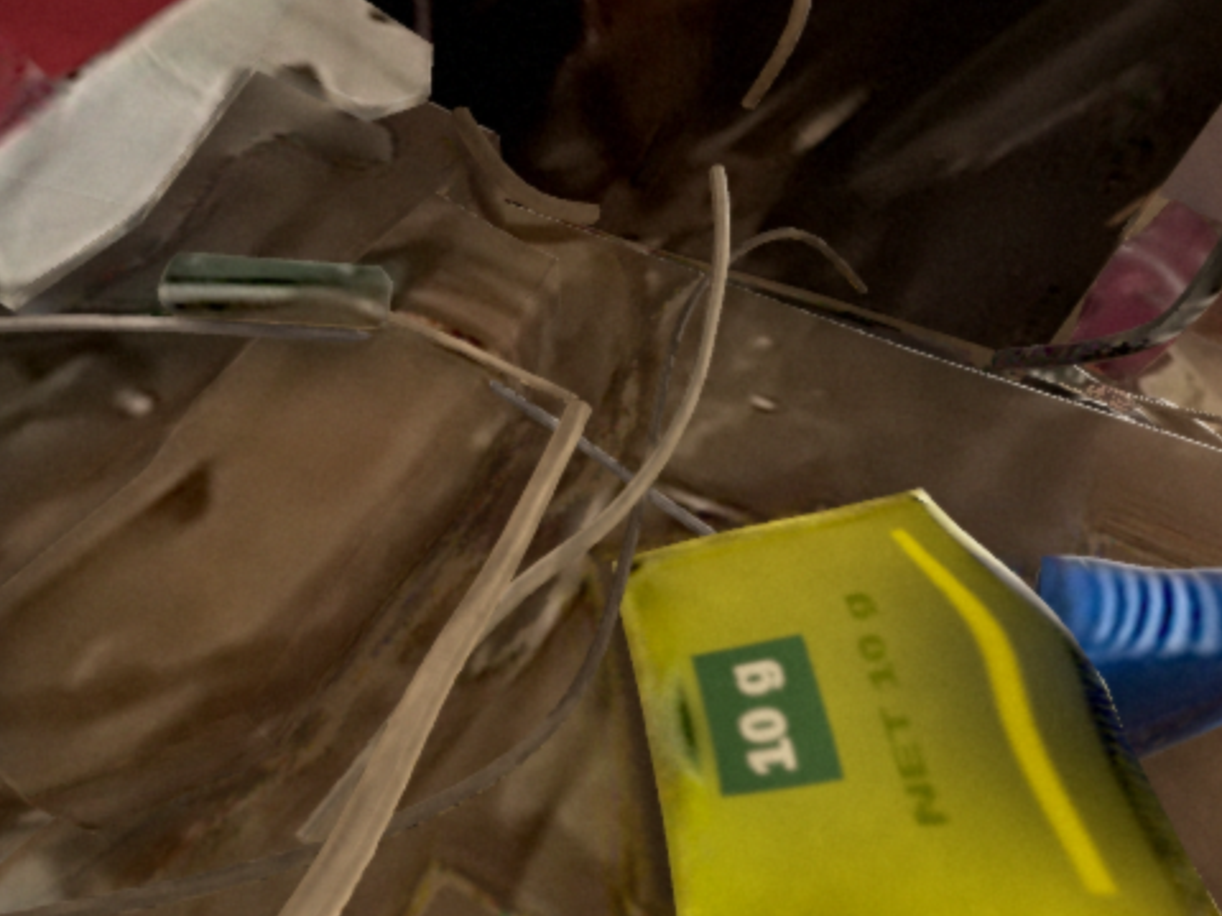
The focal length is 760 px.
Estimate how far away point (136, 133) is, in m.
0.112
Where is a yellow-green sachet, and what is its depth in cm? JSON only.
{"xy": [845, 672], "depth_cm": 9.5}
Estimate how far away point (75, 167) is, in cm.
10.7
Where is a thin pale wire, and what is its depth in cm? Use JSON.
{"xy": [197, 325], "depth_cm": 11.4}
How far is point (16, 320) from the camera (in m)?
0.109
